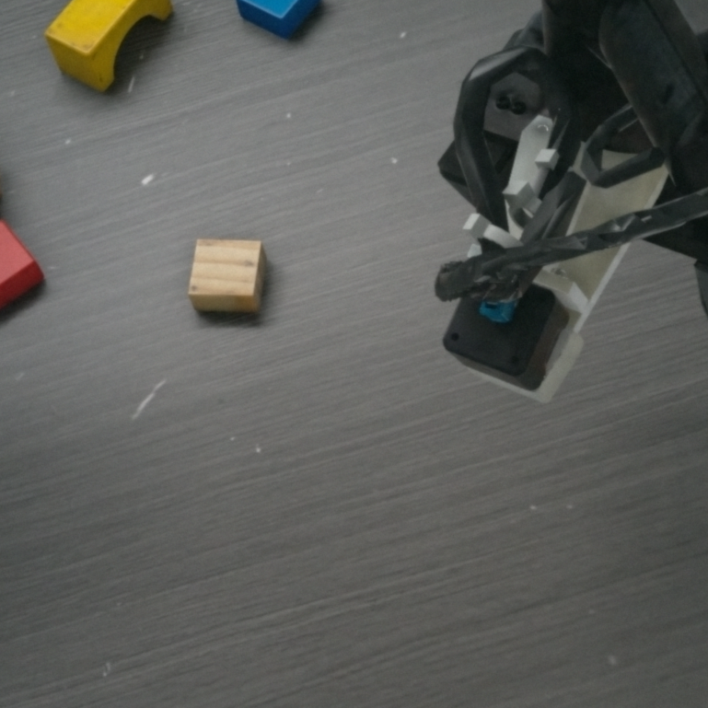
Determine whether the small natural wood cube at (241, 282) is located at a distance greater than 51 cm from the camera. Yes
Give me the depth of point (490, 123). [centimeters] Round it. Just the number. 65
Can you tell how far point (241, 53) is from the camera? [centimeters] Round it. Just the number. 90
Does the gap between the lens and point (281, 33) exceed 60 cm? Yes
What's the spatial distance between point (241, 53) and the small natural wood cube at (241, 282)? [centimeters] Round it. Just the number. 14
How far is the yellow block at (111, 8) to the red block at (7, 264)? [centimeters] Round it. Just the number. 14
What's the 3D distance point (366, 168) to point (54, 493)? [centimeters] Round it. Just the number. 21
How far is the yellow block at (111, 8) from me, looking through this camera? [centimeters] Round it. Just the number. 89
